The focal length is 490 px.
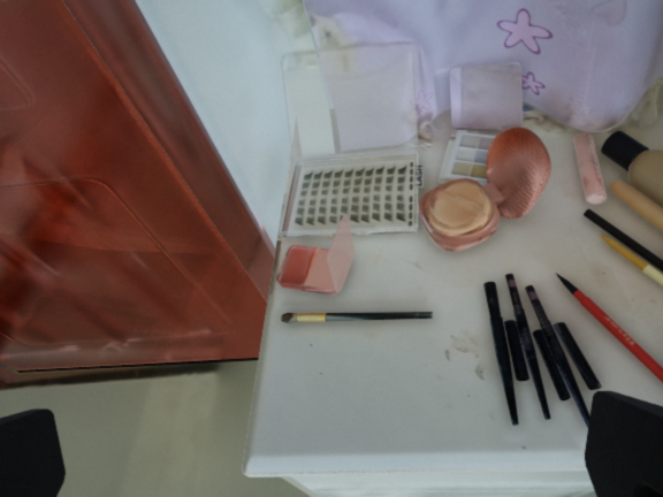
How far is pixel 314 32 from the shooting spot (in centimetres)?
46.2

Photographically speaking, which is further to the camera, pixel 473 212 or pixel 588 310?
pixel 473 212

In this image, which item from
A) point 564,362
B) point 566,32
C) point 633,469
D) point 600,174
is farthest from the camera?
point 600,174

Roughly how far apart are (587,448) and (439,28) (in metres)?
0.455

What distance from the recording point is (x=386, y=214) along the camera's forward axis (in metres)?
0.474

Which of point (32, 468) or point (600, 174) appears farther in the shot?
point (600, 174)

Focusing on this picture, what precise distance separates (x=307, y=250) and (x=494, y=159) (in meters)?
0.197

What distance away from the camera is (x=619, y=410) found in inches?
2.68

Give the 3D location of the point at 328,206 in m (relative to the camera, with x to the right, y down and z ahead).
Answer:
(-0.002, -0.043, 0.496)

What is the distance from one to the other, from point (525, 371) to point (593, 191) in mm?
186

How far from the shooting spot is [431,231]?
0.438 metres

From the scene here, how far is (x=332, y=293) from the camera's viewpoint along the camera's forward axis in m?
0.436

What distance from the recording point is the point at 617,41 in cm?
38.4

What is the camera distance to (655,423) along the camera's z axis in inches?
2.33

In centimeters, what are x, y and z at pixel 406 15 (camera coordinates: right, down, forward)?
(7.1, -21.8, 44.9)

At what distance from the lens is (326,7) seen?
1.442ft

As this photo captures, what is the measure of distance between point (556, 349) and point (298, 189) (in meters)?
0.297

